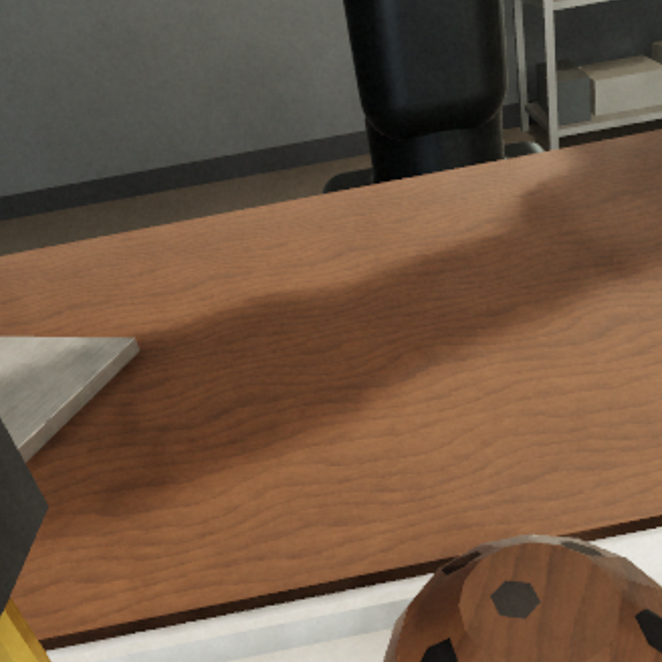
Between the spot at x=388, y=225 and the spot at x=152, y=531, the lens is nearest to the spot at x=152, y=531.
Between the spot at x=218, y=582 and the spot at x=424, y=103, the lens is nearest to the spot at x=218, y=582.
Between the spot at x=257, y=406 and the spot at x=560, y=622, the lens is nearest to the spot at x=560, y=622.
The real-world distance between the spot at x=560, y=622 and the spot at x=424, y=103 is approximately 54 centimetres.
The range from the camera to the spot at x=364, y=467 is 20 centimetres.
